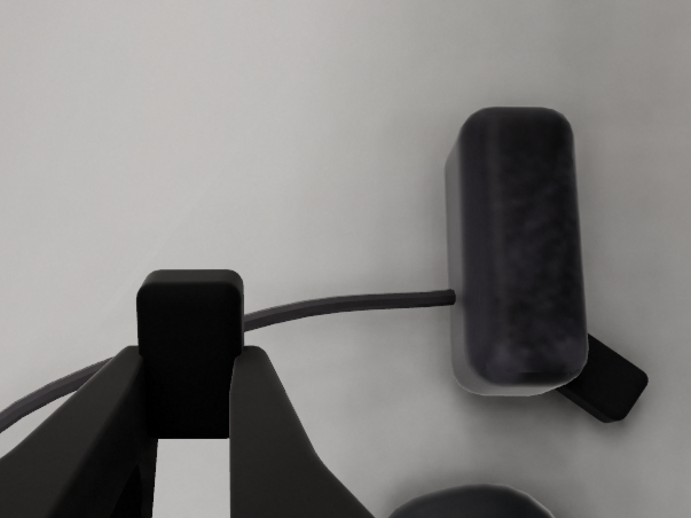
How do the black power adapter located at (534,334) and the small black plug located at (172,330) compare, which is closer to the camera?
It looks like the small black plug is nearer.
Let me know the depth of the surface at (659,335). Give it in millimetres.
Close to 272 millimetres.
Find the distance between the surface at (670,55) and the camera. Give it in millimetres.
The surface at (670,55) sits about 293 millimetres away.
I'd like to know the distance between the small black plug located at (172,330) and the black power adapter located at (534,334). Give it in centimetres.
Just about 14 centimetres.
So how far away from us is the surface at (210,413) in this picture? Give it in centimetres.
The depth is 11 centimetres.
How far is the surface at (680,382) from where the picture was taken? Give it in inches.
Around 11 inches.
